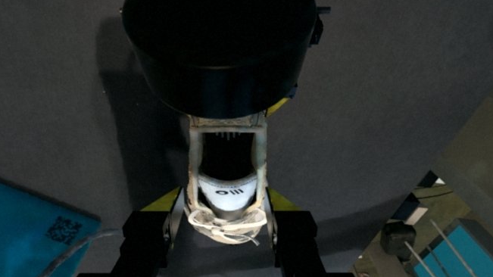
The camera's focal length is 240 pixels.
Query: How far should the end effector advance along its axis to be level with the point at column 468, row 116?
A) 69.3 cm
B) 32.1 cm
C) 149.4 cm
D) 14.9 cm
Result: D
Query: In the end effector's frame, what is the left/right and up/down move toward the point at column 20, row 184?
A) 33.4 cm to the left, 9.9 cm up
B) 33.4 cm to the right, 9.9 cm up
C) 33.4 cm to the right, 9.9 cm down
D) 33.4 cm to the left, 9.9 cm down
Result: D
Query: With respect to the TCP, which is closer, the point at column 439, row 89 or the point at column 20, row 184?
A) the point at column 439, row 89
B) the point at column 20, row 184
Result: A
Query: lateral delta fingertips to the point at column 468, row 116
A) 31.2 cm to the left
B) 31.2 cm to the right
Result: B
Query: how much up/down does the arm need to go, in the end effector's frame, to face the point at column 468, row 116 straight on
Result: 2.0 cm up
